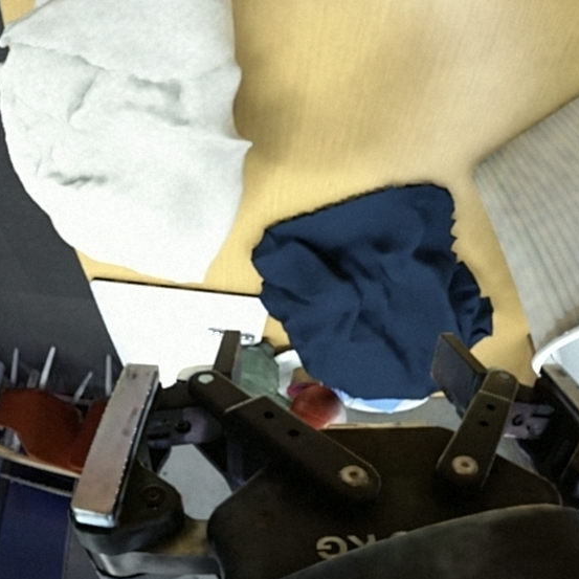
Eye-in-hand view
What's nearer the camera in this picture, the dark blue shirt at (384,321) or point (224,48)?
Point (224,48)

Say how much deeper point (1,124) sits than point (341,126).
Approximately 647mm

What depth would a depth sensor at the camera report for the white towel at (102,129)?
Approximately 167mm

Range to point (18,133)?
Approximately 184mm

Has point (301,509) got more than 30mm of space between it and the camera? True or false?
True

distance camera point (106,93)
Approximately 150mm

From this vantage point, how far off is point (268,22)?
Approximately 184mm

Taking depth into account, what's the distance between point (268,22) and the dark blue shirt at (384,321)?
Approximately 281mm

